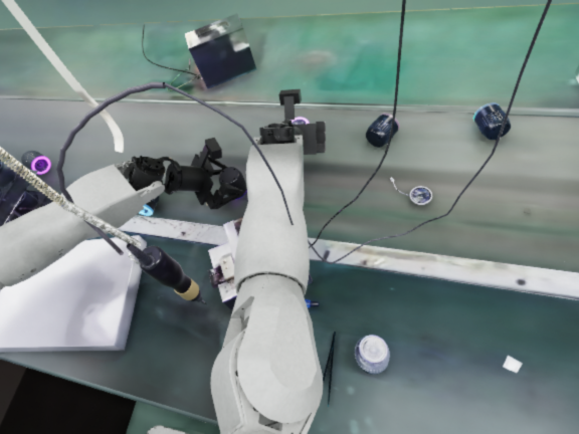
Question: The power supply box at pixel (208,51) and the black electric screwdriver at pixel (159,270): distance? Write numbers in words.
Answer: Seven hundred fifty-six millimetres

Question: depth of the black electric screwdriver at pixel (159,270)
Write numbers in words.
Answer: Five hundred seventy-five millimetres

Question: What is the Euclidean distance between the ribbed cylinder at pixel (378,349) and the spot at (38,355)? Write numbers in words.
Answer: Seven hundred forty-two millimetres

